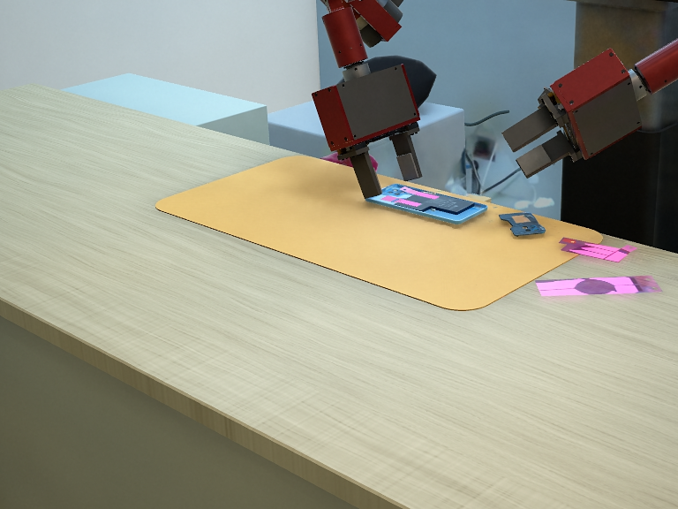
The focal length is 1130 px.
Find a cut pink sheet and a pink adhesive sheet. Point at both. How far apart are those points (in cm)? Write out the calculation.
Cut pink sheet: at (610, 251), depth ≈ 136.6 cm
Pink adhesive sheet: at (613, 282), depth ≈ 128.6 cm
Difference in the image plane ≈ 3.9 cm
Depth difference = 136.6 - 128.6 = 8.0 cm
Straight-line distance = √(difference in the image plane² + depth difference²) = √(3.9² + 8.0²) = 8.9 cm
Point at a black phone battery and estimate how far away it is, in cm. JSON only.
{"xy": [454, 208], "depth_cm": 150.4}
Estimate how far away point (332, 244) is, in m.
1.429
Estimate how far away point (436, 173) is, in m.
2.655
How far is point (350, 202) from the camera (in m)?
1.568
